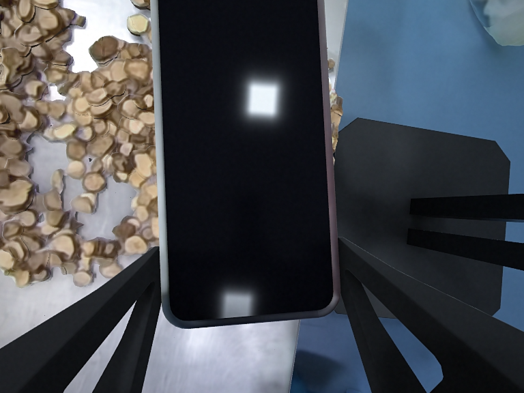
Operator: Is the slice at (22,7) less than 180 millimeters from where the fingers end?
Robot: No
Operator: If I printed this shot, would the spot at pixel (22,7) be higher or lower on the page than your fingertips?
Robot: Higher
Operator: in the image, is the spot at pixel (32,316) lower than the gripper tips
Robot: Yes
